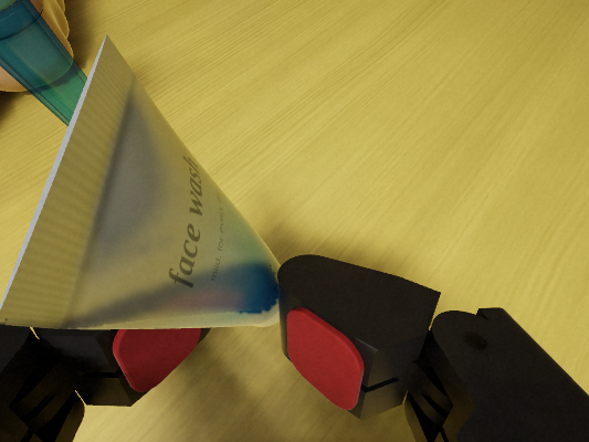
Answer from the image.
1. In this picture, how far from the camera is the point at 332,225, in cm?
20.0
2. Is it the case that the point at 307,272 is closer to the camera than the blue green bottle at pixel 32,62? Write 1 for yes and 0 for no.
1
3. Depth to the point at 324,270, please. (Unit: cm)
10.1
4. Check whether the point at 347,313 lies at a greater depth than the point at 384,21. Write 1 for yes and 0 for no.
0
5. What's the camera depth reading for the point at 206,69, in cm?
27.5
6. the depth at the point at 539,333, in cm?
16.8
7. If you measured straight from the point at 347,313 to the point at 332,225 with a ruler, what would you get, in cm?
12.0
